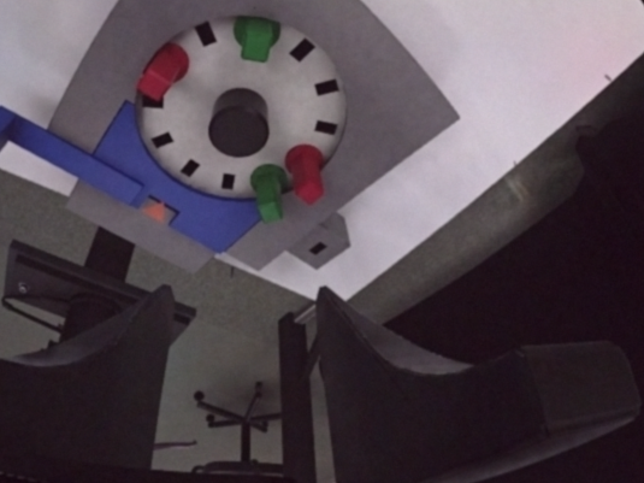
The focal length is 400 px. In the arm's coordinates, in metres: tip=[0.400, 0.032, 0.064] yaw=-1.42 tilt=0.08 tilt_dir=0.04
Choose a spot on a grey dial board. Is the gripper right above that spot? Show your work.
Grey dial board: pixel (336, 102)
Where the gripper would land: (249, 138)
Error right in the image ≈ 0.052 m
Error up in the image ≈ 0.011 m
Image right, in the arm's axes = (cos(yaw), sin(yaw)) = (cos(-1.42), sin(-1.42)) = (0.150, -0.989)
Image up, in the arm's axes = (-sin(yaw), cos(yaw)) = (0.989, 0.150)
Move = error right * image right + error up * image up = 0.052 * (0.150, -0.989) + 0.011 * (0.989, 0.150) = (0.019, -0.050) m
Target = tip + move = (0.400, 0.032) + (0.019, -0.050) = (0.419, -0.018) m
Distance to move = sqrt(0.019^2 + (-0.050)^2) = 0.053 m
Lined up (within 0.02 m)? 0.053 >= 0.02, so no
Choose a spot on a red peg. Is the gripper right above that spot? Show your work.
Red peg: pixel (157, 75)
Where the gripper would land: (249, 138)
Error right in the image ≈ -0.045 m
Error up in the image ≈ 0.042 m
Image right, in the arm's axes = (cos(yaw), sin(yaw)) = (cos(-1.42), sin(-1.42)) = (0.150, -0.989)
Image up, in the arm's axes = (-sin(yaw), cos(yaw)) = (0.989, 0.150)
Move = error right * image right + error up * image up = -0.045 * (0.150, -0.989) + 0.042 * (0.989, 0.150) = (0.035, 0.051) m
Target = tip + move = (0.400, 0.032) + (0.035, 0.051) = (0.435, 0.083) m
Distance to move = sqrt(0.035^2 + 0.051^2) = 0.062 m
Lined up (within 0.02 m)? 0.062 >= 0.02, so no
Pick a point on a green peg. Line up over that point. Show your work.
Green peg: pixel (266, 177)
Where the gripper would land: (249, 138)
Error right in the image ≈ 0.011 m
Error up in the image ≈ -0.041 m
Image right, in the arm's axes = (cos(yaw), sin(yaw)) = (cos(-1.42), sin(-1.42)) = (0.150, -0.989)
Image up, in the arm's axes = (-sin(yaw), cos(yaw)) = (0.989, 0.150)
Move = error right * image right + error up * image up = 0.011 * (0.150, -0.989) + (-0.041) * (0.989, 0.150) = (-0.039, -0.017) m
Target = tip + move = (0.400, 0.032) + (-0.039, -0.017) = (0.361, 0.015) m
Distance to move = sqrt((-0.039)^2 + (-0.017)^2) = 0.043 m
Already lined up (within 0.02 m)? 0.043 >= 0.02, so no
